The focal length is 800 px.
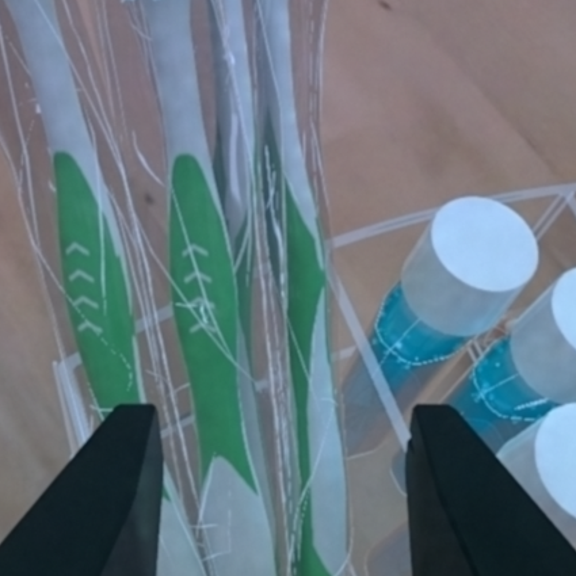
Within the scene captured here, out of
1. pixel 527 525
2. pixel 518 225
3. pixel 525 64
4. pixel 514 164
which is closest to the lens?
pixel 527 525

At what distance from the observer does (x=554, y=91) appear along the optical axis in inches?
12.65

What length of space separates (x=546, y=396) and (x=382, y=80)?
18.1cm

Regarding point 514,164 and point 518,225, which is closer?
point 518,225

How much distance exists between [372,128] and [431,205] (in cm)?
3.8

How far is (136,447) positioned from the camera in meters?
0.074

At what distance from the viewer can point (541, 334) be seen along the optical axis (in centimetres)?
15.3

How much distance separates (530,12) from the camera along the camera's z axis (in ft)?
1.124

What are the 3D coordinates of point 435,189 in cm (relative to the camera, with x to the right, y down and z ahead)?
(5.3, -3.5, 28.6)

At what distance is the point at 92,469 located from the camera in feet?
0.233

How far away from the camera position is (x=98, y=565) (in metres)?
0.061

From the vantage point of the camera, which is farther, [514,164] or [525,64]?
[525,64]

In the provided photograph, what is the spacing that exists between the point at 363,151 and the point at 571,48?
11.4 centimetres

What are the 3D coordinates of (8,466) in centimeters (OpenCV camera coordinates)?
(-7.5, 4.8, 21.5)

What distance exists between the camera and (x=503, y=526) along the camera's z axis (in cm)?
6.4

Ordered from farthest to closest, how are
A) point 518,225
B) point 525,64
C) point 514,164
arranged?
point 525,64
point 514,164
point 518,225

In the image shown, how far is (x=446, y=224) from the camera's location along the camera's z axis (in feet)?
0.508

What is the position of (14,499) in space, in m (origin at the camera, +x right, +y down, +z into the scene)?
(-0.072, 0.055, 0.211)

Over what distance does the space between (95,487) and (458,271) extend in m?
0.097

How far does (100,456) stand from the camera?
0.239 ft

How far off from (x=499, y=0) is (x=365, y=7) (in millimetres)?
62
